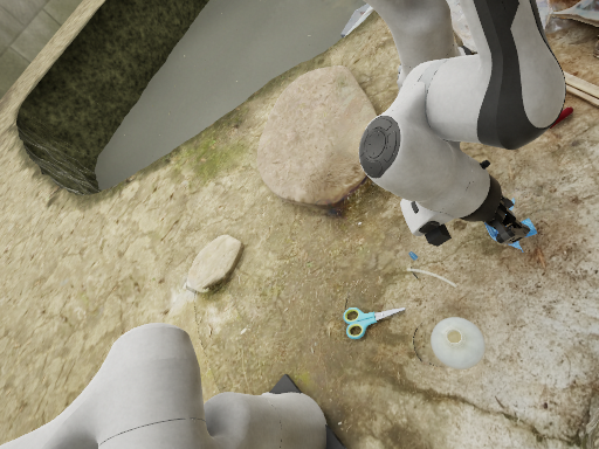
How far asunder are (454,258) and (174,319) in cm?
67.8

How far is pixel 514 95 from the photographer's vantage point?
1.105 feet

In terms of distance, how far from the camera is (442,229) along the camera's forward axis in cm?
53.2

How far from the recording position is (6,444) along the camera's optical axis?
0.413m

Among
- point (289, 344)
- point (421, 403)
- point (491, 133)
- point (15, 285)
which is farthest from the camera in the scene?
point (15, 285)

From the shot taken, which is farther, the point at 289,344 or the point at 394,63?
the point at 394,63

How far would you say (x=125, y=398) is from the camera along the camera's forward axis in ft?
1.224

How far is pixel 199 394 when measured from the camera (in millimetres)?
415

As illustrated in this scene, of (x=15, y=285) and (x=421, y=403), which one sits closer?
(x=421, y=403)

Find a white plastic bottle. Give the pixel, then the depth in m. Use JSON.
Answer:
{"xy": [458, 347], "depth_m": 0.546}

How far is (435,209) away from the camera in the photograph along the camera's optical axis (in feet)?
1.581

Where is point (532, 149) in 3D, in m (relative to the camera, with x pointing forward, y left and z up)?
(0.709, -0.461, 0.149)

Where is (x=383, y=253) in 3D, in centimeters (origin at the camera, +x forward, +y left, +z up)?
(75.0, -17.5, -6.0)

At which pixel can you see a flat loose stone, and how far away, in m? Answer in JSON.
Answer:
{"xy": [227, 257], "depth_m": 0.899}

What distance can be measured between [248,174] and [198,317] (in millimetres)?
423

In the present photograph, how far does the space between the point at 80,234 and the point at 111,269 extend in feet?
0.978

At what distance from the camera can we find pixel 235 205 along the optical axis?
3.328 ft

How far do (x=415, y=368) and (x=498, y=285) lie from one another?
0.671ft

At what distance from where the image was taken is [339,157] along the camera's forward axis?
863mm
